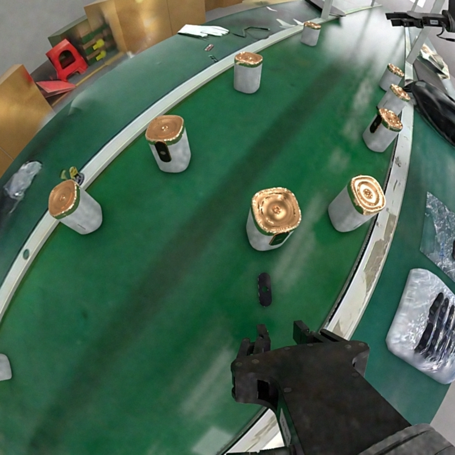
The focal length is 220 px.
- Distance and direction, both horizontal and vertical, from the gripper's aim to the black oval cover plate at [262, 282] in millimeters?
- left 2 mm; up 28 mm
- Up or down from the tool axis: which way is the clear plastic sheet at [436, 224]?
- up
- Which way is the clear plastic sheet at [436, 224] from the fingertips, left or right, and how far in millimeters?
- right 342 mm
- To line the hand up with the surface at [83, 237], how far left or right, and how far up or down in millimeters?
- left 262 mm; up 81 mm
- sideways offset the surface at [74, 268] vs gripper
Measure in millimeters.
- left 271 mm
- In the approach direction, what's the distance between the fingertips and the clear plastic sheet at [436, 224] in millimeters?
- 99 mm
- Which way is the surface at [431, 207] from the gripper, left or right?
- right
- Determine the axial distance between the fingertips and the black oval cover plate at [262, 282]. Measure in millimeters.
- 88 mm
